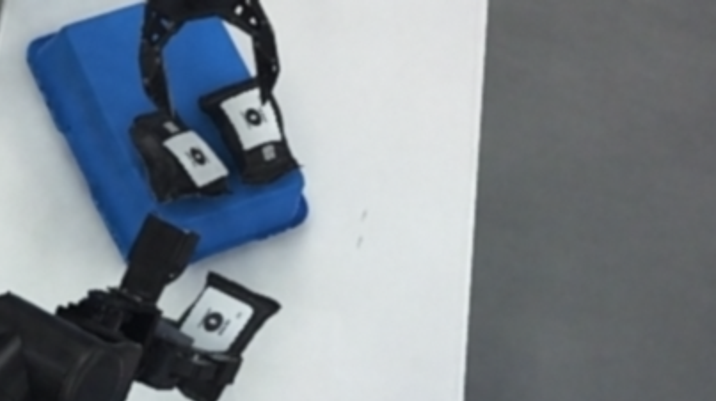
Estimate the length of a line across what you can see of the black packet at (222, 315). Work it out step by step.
True size ≈ 6.8 cm
Opposite edges: (197, 300), (254, 335)
Apparent size = √((254 − 197)² + (335 − 300)²) = 67 px
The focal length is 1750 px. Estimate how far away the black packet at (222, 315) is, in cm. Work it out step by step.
Depth = focal length × true size / apparent size = 1750 × 6.8 / 67 = 177.6 cm
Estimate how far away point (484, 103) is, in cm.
311.3
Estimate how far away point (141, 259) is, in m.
1.552
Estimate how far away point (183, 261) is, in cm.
154.5
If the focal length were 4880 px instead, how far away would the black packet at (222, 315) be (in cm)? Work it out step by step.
Depth = focal length × true size / apparent size = 4880 × 6.8 / 67 = 495.3 cm
